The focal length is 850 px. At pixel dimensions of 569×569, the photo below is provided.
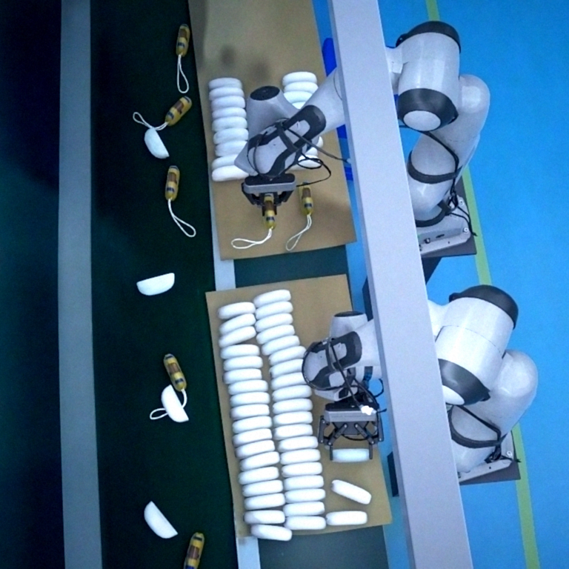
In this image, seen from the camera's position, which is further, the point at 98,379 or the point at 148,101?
the point at 148,101

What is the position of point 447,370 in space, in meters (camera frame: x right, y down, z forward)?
(0.266, 0.141, 1.384)

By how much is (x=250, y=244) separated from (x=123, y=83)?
608 millimetres

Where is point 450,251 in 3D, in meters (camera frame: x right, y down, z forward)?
(0.430, -0.086, 2.205)

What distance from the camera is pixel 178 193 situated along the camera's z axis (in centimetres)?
226.2

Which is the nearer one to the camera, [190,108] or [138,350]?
[138,350]

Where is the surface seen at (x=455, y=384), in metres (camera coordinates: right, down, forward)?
(0.277, 0.162, 1.378)

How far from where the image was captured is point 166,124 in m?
2.317

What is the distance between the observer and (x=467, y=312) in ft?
4.692

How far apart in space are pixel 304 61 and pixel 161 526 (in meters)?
1.308

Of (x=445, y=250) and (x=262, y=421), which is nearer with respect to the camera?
(x=262, y=421)

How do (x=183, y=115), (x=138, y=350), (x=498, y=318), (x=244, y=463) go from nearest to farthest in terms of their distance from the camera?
(x=498, y=318) → (x=244, y=463) → (x=138, y=350) → (x=183, y=115)

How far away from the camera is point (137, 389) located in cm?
208.0

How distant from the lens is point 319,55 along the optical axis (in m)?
2.402

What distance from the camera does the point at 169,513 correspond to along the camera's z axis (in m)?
1.984

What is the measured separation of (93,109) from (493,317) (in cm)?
137.8

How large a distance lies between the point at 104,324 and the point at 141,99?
2.151 feet

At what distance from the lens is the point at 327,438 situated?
1949 mm

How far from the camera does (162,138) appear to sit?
2.316 m

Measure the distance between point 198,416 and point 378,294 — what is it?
1.041 m

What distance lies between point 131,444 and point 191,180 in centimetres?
71.5

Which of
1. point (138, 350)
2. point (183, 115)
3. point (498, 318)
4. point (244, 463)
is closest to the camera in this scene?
point (498, 318)

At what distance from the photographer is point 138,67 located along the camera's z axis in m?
2.389
